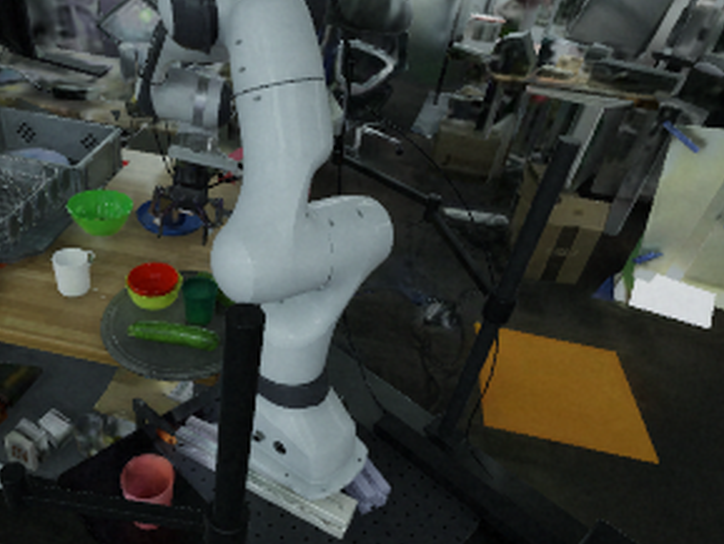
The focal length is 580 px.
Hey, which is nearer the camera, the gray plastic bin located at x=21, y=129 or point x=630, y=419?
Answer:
the gray plastic bin located at x=21, y=129
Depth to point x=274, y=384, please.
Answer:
about 80.5 cm
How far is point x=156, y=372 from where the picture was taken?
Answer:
about 105.1 cm
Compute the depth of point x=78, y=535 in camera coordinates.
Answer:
about 149.3 cm
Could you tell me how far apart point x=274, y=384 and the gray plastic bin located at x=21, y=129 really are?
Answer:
about 136.5 cm
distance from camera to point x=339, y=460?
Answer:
about 84.8 cm
